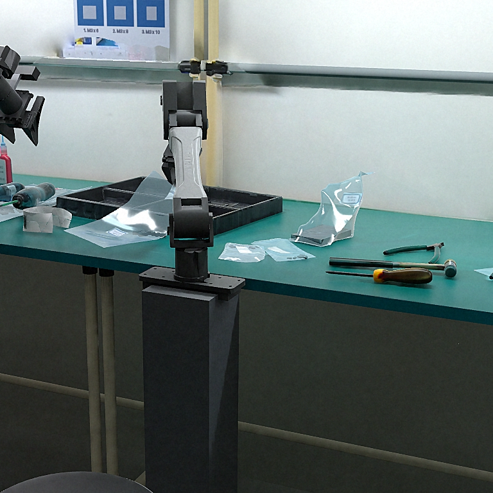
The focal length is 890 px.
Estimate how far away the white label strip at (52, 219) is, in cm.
211.6
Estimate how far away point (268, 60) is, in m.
2.37
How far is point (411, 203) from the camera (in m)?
2.30
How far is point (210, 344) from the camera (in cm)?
164.6
